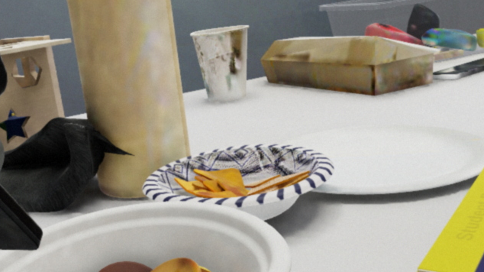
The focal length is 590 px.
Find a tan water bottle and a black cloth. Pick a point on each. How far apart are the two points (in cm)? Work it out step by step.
Tan water bottle: at (146, 63), depth: about 49.9 cm
Black cloth: at (76, 150), depth: about 49.3 cm
Difference across the image: about 9.3 cm
Depth difference = 49.9 - 49.3 = 0.6 cm
Distance = sqrt(difference across the image^2 + depth difference^2) = sqrt(9.3^2 + 0.6^2) = 9.3 cm
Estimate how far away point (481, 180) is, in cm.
33.7
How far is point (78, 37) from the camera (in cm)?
51.0
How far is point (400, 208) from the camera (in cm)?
42.9
